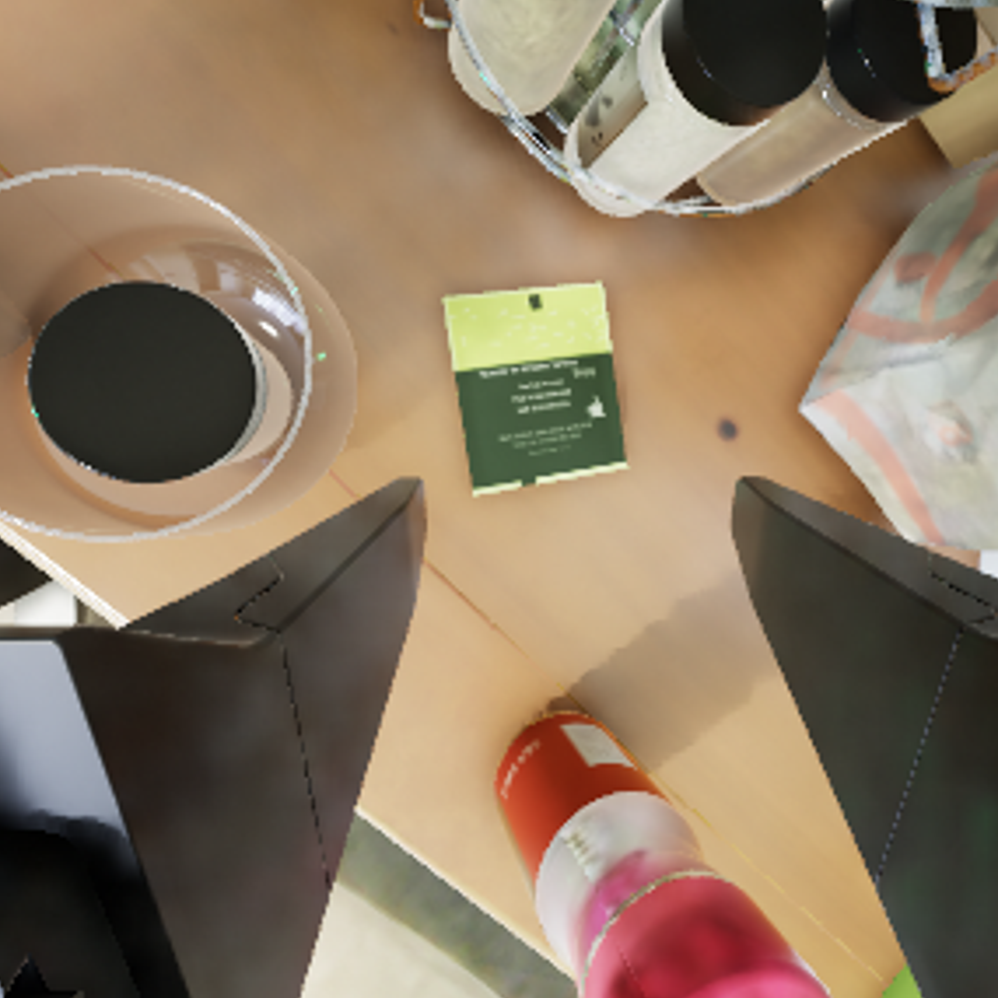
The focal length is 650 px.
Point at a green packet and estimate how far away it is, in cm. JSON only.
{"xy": [558, 418], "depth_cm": 25.3}
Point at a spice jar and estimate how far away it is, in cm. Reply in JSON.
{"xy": [506, 8], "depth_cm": 18.0}
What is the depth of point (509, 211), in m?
0.25
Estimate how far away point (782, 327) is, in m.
0.29
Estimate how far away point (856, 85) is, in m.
0.18
